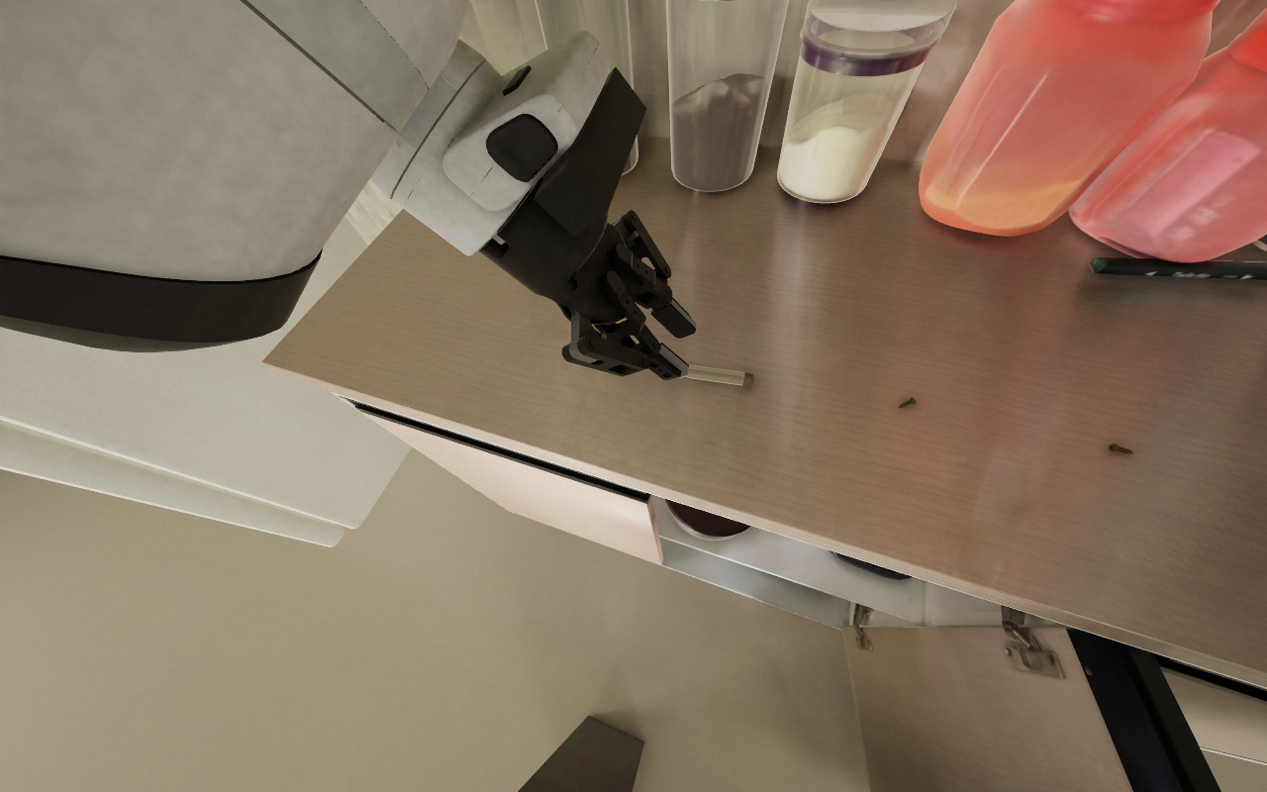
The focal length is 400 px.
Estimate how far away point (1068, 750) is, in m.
0.35
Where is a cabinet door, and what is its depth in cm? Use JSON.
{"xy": [539, 492], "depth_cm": 60.4}
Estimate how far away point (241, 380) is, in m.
0.81
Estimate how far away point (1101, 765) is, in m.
0.32
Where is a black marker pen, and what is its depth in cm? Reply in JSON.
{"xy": [1176, 270], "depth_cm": 36.8}
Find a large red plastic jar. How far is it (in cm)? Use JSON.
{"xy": [1044, 62], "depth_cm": 30.6}
